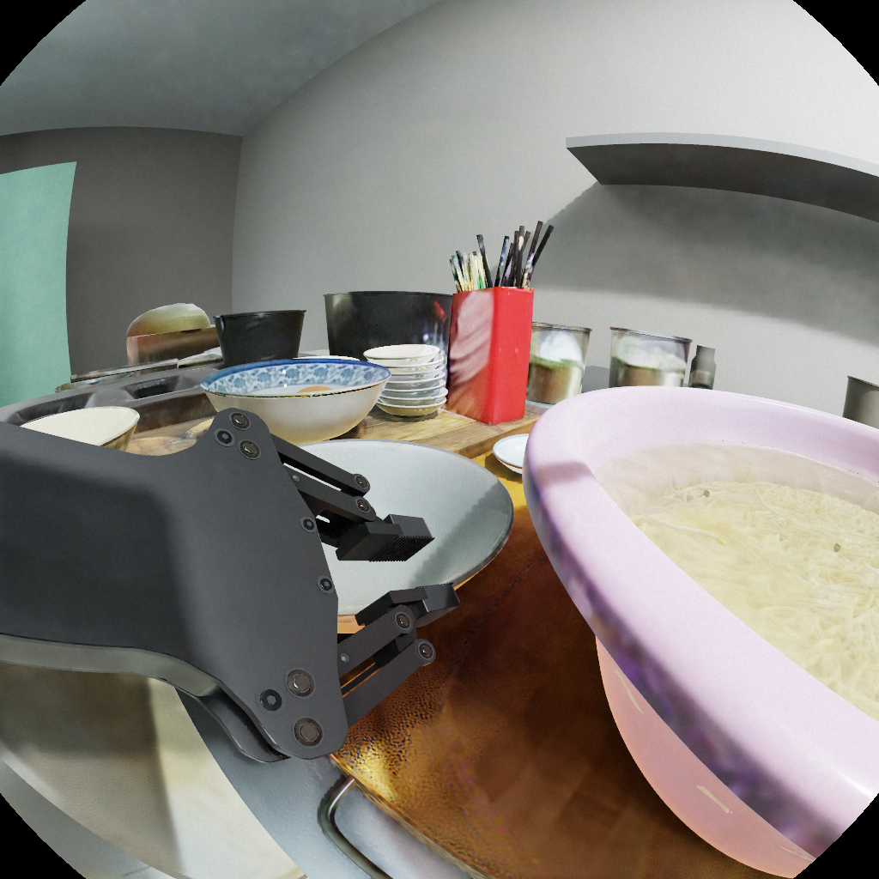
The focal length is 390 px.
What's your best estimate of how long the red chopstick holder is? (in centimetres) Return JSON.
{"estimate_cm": 16.5}
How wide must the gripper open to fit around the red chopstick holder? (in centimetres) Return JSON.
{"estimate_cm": 10.7}
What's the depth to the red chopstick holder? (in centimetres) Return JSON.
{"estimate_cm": 48.7}
